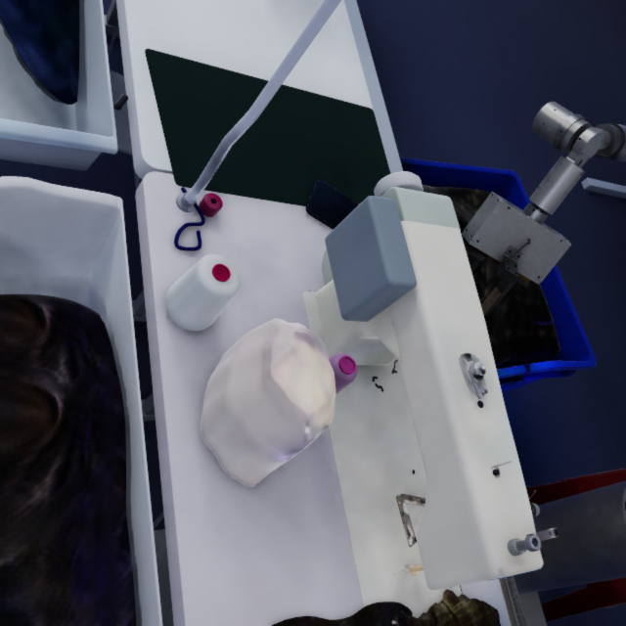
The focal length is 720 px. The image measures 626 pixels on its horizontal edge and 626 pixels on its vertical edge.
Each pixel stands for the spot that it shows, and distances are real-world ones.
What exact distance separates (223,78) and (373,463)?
28.09 inches

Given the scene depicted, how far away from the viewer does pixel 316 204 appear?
124.8 cm

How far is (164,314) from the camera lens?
1015 millimetres

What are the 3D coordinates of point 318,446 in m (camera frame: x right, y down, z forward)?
(0.008, 0.195, 1.053)

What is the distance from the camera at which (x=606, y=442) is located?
261.0 centimetres

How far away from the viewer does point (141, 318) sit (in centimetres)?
182.6

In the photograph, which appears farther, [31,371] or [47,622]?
[31,371]

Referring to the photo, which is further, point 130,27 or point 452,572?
point 130,27

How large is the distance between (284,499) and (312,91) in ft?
2.60

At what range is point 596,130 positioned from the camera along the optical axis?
3.532 ft

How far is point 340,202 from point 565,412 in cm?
163.6

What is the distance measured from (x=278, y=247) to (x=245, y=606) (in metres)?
0.55

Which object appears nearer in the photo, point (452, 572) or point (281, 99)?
point (452, 572)

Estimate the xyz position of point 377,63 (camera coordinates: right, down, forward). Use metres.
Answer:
(0.257, -1.001, 2.880)

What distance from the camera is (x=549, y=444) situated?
245.0cm

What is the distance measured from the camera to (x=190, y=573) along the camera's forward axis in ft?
2.89

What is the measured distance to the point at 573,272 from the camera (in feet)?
9.72
